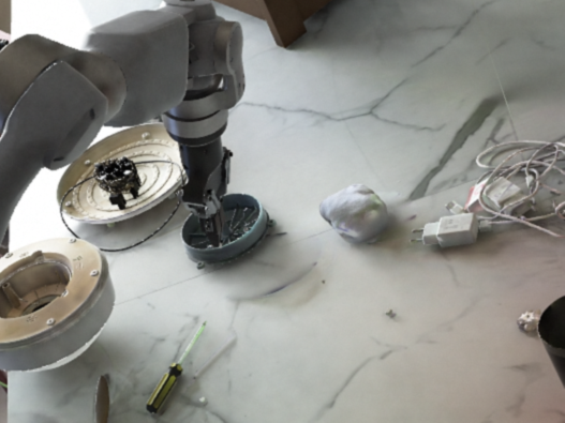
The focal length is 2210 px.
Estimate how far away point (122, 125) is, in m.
2.212
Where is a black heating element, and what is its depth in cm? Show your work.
Location: (128, 176)
Edge pixels: (103, 189), (138, 172)
Size in the image = √((138 − 103)² + (189 − 172)²) = 39 px
Real size ≈ 5.0 cm
Distance = focal length × real size ÷ size in the image = 2210 × 5.0 ÷ 39 = 283.3 cm
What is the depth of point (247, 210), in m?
2.727
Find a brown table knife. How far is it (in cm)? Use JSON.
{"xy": [100, 396], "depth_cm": 257.4}
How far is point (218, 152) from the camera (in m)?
2.482
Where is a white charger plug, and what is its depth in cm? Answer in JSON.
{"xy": [434, 235], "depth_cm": 254.2}
